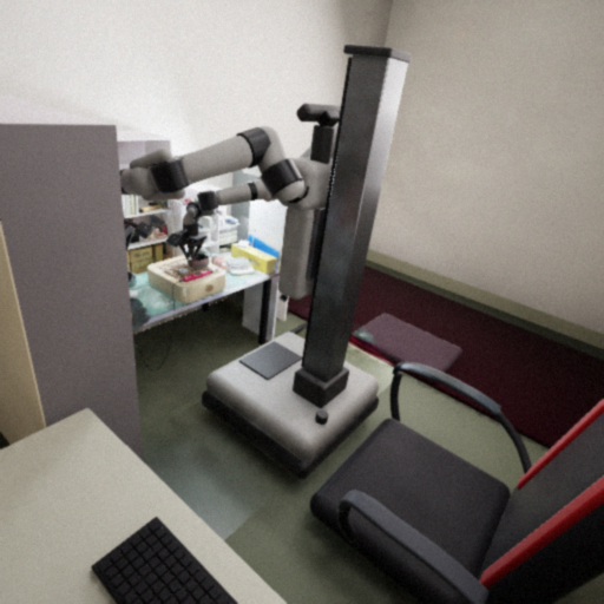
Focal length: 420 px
the beige rounded rectangular box at column 215, row 282 or the long yellow box at column 268, row 268 nearer to camera
The beige rounded rectangular box
How far off is pixel column 552, row 599 from whoever took this picture in feet?
2.6 ft
Along the viewing direction, how far away is pixel column 412, row 150 in feet?
9.0 ft
